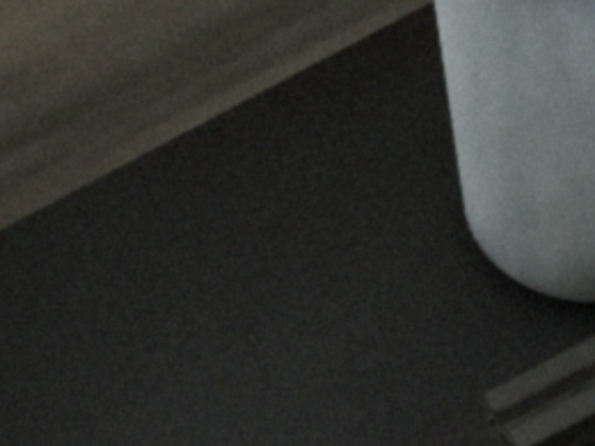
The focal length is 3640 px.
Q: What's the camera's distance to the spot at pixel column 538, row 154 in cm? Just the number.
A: 114
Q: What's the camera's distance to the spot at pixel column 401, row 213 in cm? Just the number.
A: 125
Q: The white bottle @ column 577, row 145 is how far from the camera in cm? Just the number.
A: 113
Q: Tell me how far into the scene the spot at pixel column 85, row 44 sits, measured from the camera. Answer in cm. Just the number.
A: 223
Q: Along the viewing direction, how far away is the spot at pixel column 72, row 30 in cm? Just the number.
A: 224
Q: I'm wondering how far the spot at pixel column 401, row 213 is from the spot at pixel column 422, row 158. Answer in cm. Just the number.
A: 2
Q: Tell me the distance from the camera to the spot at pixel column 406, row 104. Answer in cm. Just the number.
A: 127
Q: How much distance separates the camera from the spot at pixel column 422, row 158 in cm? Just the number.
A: 126
